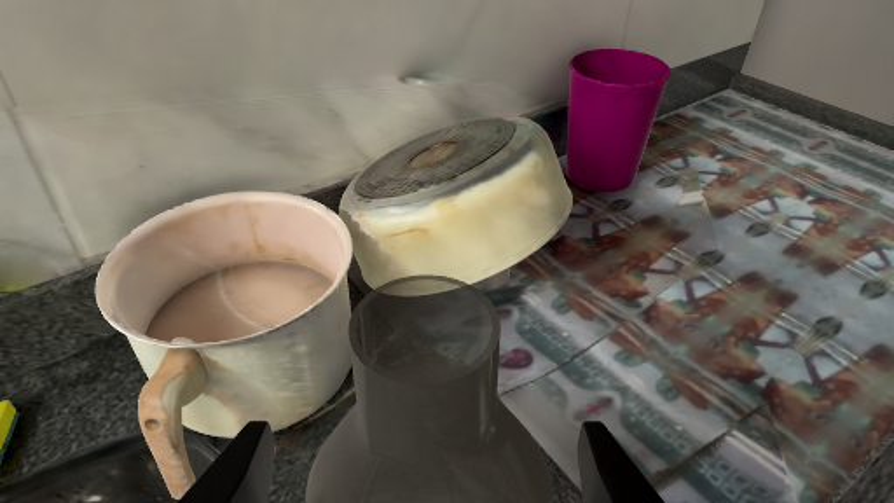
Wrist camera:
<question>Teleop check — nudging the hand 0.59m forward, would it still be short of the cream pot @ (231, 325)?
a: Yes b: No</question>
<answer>b</answer>
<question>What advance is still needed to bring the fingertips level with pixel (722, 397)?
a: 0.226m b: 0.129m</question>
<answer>a</answer>
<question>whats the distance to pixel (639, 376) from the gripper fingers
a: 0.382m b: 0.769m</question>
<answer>a</answer>
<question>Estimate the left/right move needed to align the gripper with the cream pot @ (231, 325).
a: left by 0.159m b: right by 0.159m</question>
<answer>a</answer>
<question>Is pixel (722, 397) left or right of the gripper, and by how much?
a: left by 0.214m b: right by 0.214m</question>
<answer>b</answer>
